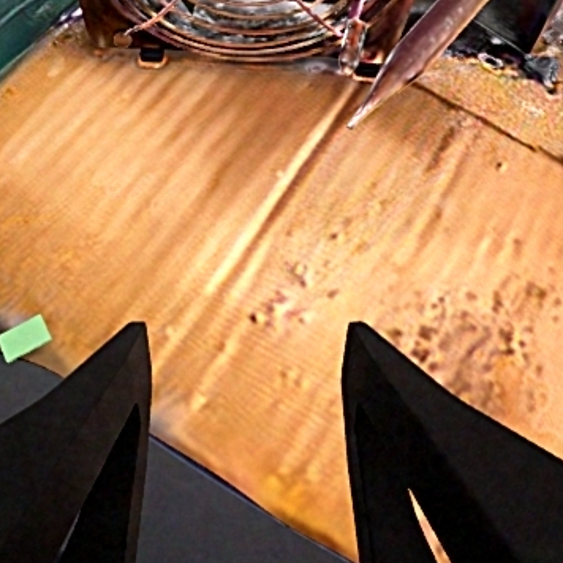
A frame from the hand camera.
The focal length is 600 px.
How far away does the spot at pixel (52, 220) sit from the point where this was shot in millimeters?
203
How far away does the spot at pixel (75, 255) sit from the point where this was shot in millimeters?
198
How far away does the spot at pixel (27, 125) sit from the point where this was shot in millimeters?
220
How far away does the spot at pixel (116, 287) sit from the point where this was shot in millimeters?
195
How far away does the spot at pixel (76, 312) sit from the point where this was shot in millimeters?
190
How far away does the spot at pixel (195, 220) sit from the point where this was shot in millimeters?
207
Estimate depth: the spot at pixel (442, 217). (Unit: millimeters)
215
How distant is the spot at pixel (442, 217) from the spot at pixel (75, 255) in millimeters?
133
